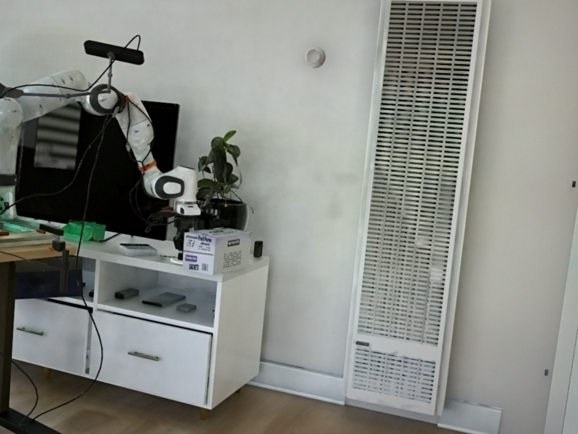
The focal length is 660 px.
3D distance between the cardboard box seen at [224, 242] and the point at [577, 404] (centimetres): 152
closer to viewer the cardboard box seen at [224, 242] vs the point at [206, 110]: cardboard box seen at [224, 242]
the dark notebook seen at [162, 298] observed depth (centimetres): 275
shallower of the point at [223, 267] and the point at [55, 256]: point at [55, 256]
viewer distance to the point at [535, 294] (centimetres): 260
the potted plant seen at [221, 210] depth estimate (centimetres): 263
